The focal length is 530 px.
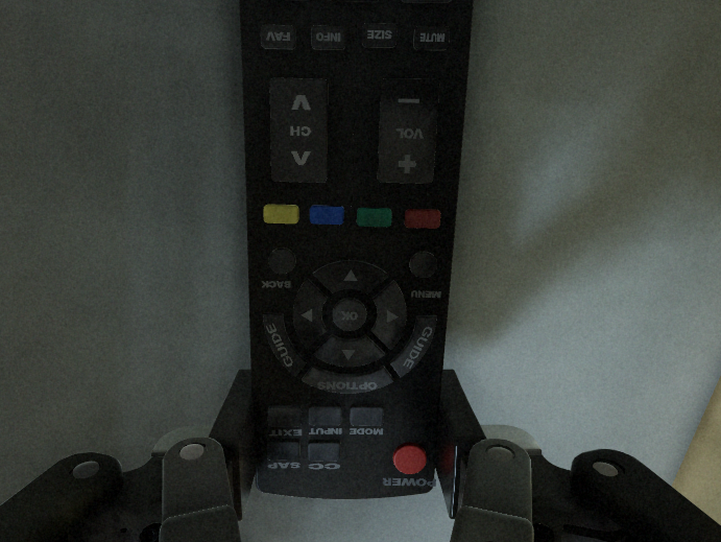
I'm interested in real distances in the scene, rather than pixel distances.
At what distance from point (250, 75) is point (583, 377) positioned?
137 millimetres

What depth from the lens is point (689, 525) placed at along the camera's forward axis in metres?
0.09

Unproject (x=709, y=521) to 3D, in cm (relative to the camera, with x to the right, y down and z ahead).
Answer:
(5.7, 4.1, 8.8)

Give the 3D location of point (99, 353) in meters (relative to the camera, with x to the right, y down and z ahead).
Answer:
(-0.082, 0.026, 0.164)

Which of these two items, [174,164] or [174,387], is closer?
[174,164]

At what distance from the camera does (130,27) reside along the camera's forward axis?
137 mm

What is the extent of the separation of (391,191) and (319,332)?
37 mm

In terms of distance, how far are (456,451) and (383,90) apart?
0.255 feet

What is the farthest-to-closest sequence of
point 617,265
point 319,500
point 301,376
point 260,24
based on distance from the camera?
point 319,500 > point 617,265 > point 301,376 > point 260,24

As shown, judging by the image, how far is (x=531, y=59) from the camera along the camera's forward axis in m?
0.14

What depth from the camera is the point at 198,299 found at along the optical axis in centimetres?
16.0

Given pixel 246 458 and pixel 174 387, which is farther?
pixel 174 387

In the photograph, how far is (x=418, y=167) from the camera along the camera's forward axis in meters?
0.11

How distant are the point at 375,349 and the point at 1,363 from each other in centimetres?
12.3

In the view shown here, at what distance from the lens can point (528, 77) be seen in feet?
0.48

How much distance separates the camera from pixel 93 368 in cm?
16.5

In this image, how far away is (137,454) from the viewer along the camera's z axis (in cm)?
17.5

